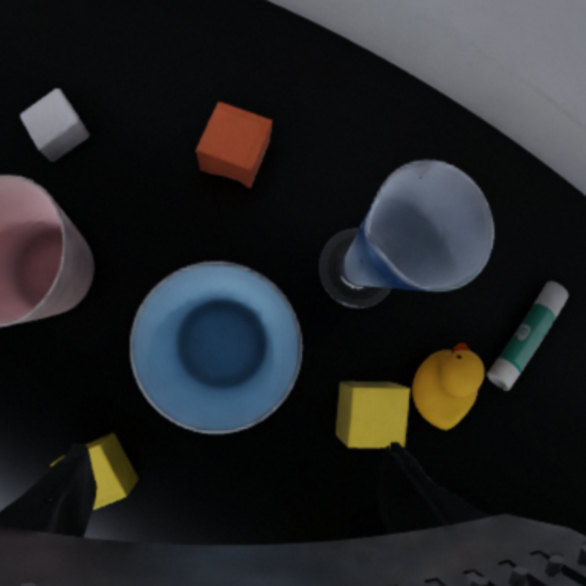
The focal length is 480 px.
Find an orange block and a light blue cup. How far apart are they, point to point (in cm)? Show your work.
Orange block: pixel (237, 135), depth ~ 26.9 cm
Light blue cup: pixel (212, 365), depth ~ 28.1 cm
Difference in the image plane ~ 13.7 cm
Depth difference = 28.1 - 26.9 = 1.2 cm
Distance = sqrt(difference in the image plane**2 + depth difference**2) = sqrt(13.7**2 + 1.2**2) = 13.8 cm
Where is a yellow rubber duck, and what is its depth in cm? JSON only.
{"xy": [441, 380], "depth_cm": 25.2}
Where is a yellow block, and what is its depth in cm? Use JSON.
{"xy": [382, 415], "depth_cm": 24.4}
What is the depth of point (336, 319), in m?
0.287
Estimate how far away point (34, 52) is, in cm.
32.1
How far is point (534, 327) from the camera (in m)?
0.265
